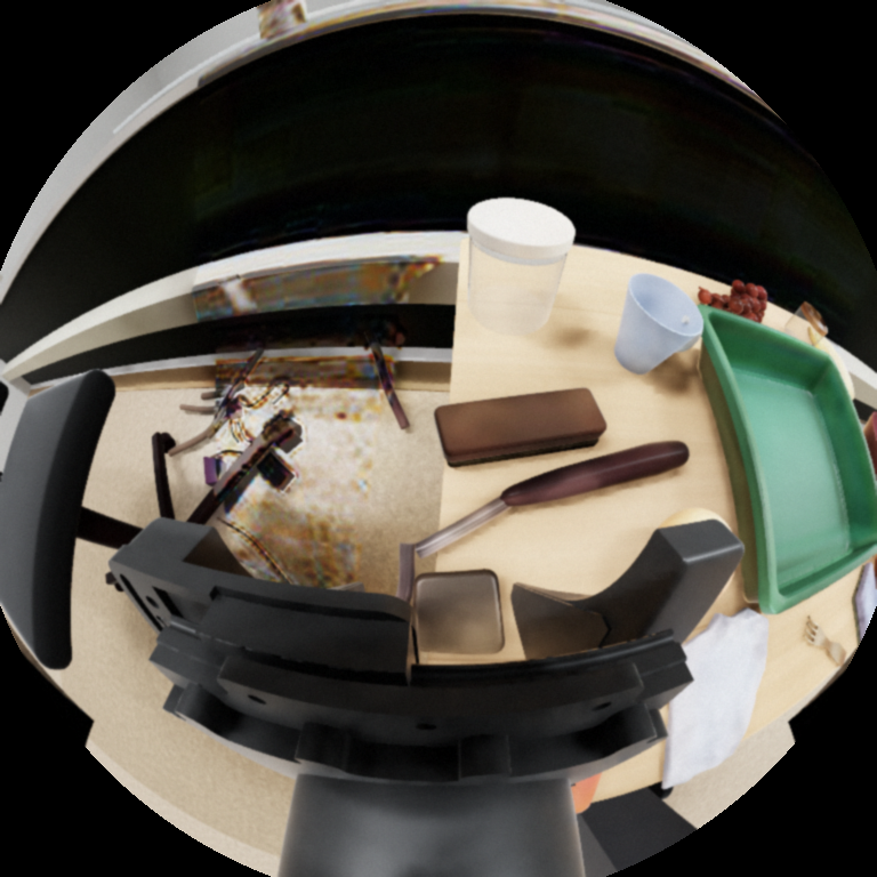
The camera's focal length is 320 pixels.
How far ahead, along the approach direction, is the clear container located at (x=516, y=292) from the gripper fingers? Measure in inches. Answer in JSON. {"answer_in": 5.9}
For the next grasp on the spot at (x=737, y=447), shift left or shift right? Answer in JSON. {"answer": "right"}
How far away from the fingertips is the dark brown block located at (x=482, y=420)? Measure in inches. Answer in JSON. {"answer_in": 4.5}
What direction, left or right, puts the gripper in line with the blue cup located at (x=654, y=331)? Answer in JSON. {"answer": "right"}
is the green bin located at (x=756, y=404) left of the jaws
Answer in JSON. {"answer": false}
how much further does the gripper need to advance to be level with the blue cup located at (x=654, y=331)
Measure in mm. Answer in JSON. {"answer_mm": 108}
